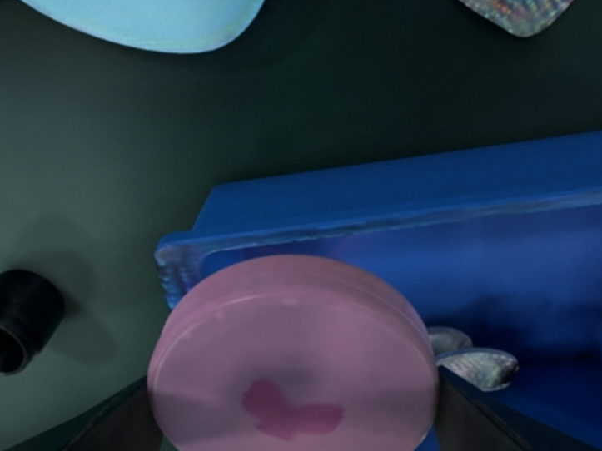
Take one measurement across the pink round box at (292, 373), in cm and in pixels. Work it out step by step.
Physical span ≈ 7.0 cm
Edge pixels: (148, 373), (437, 373)
Span in pixels = 437 - 148 = 289 px
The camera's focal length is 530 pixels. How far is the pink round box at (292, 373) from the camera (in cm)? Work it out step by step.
Distance from the camera = focal length × physical span / span in pixels = 530 × 7.0 / 289 = 12.8 cm
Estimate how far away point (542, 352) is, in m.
0.264
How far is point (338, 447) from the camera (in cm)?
14.1
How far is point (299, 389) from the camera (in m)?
0.129
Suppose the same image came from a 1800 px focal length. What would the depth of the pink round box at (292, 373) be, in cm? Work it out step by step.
Distance from the camera = focal length × physical span / span in pixels = 1800 × 7.0 / 289 = 43.6 cm
